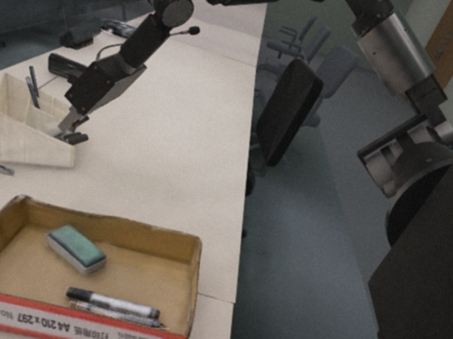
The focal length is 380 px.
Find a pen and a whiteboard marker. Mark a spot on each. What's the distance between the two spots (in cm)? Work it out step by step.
Pen: at (158, 325), depth ≈ 58.3 cm
Whiteboard marker: at (68, 293), depth ≈ 57.8 cm
Offset in the image plane ≈ 14.7 cm
Depth offset = 58.3 − 57.8 = 0.5 cm
Straight-line distance = √(offset in the image plane² + depth offset²) = √(14.7² + 0.5²) = 14.7 cm
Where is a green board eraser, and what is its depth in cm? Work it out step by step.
Location: (75, 241)
Opposite edges: (52, 230), (99, 269)
Apparent size = √((99 − 52)² + (269 − 230)²) = 61 px
Real size ≈ 10.5 cm
Distance from the camera = focal length × real size ÷ apparent size = 380 × 10.5 ÷ 61 = 65.4 cm
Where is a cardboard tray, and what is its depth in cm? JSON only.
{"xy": [26, 278], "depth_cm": 59.4}
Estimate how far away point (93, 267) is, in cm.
63.4
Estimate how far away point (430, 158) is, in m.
0.62
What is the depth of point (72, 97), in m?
0.60
